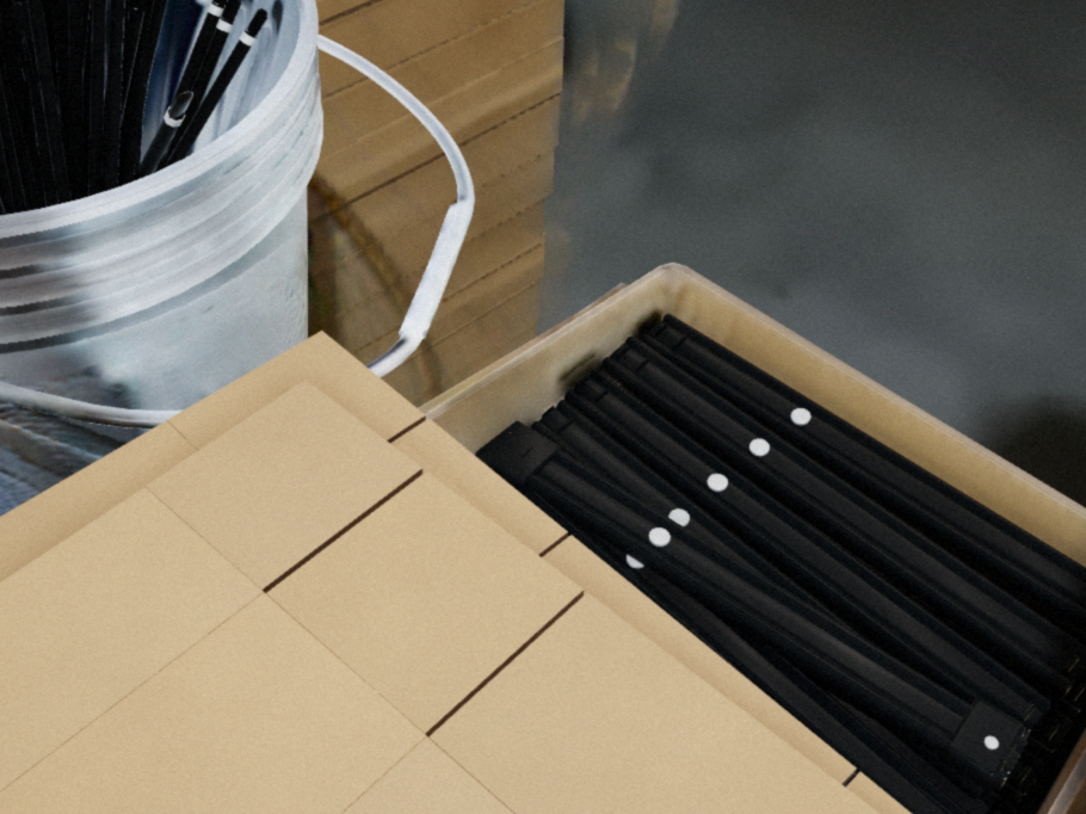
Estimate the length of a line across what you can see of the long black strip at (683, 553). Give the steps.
True span ~ 28.4 cm
Edge pixels: (497, 435), (1015, 764)
Span in the image = sqrt((1015 - 497)**2 + (764 - 435)**2) = 614 px
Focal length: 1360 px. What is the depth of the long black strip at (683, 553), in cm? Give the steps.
Distance = focal length * true span / span in the image = 1360 * 28.4 / 614 = 62.9 cm
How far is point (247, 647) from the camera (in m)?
0.336
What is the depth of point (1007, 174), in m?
1.849
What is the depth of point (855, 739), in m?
0.599
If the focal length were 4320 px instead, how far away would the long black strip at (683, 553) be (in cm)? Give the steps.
Distance = focal length * true span / span in the image = 4320 * 28.4 / 614 = 199.8 cm
